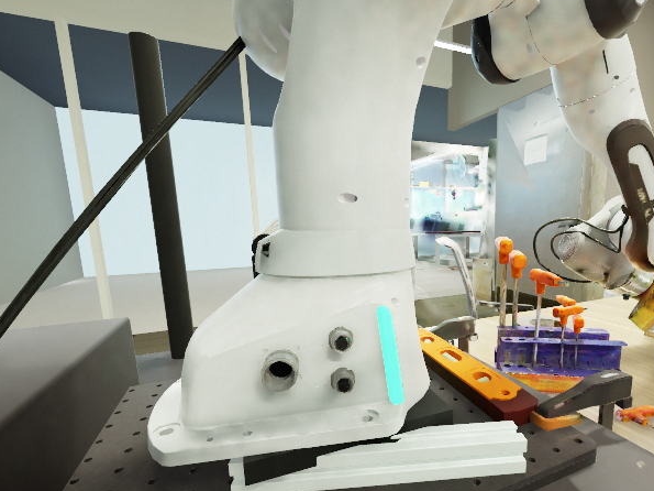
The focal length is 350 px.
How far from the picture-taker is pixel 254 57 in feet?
1.21

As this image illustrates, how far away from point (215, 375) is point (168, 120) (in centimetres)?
22.7

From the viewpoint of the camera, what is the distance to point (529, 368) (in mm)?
494

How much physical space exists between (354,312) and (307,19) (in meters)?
0.19

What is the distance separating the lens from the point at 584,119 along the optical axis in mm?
484

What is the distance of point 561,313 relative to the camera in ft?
1.55

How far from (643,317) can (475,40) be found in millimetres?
573

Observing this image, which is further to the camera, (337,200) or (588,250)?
(588,250)

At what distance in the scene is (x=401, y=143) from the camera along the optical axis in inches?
10.33

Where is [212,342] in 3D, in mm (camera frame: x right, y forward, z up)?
(-71, 247, -67)

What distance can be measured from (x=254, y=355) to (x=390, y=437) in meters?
0.11

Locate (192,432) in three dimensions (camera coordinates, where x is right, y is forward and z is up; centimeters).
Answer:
(-8.4, 24.0, -12.5)

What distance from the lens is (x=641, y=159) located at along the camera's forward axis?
17.20 inches

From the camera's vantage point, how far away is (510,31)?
1.433ft

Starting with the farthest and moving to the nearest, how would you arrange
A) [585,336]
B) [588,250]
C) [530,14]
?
[588,250], [585,336], [530,14]

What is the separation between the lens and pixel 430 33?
0.789 feet

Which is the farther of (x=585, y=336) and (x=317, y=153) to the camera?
(x=585, y=336)
